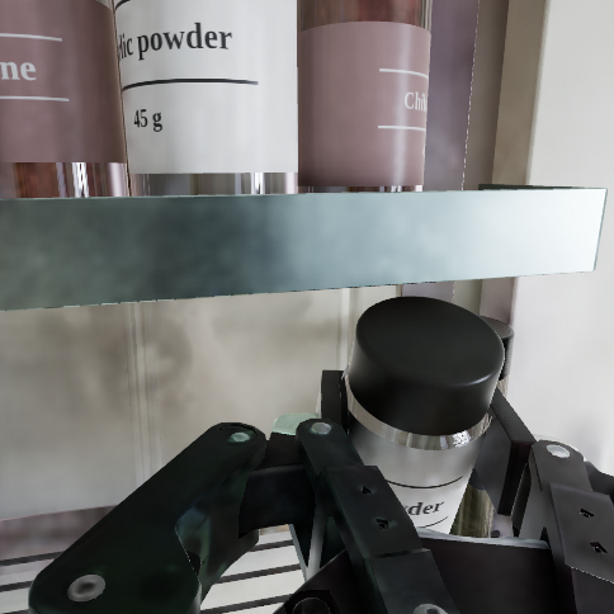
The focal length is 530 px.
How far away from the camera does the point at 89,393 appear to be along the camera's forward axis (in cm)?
20.7

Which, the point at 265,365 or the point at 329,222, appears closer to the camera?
the point at 329,222

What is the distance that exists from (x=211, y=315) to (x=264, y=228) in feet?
0.283

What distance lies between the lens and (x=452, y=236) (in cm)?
14.8

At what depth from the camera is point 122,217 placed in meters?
0.123

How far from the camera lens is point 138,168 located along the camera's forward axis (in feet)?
0.440

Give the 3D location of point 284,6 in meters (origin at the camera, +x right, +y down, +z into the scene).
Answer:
(-0.005, -0.073, 0.130)

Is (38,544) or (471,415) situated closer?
(471,415)

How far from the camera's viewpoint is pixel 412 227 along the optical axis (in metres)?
0.144

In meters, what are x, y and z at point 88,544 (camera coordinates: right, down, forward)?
(-0.034, 0.037, 0.082)

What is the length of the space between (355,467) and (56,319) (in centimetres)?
14.2

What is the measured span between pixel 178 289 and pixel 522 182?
14.6cm

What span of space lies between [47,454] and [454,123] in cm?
20.8

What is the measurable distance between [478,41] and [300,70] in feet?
0.319

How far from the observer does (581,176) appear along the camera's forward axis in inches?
8.28

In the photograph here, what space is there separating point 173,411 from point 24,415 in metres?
0.055

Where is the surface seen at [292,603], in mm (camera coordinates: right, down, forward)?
(-2, 45, 81)

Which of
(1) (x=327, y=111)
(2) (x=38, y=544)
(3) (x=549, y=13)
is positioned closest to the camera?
(1) (x=327, y=111)

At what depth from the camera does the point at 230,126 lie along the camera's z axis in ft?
0.415

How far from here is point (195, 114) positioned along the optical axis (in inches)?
4.91

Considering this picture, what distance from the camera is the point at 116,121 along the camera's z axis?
0.513 feet

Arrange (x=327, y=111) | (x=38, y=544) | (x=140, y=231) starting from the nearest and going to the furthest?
(x=140, y=231)
(x=327, y=111)
(x=38, y=544)

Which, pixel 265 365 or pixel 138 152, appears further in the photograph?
pixel 265 365
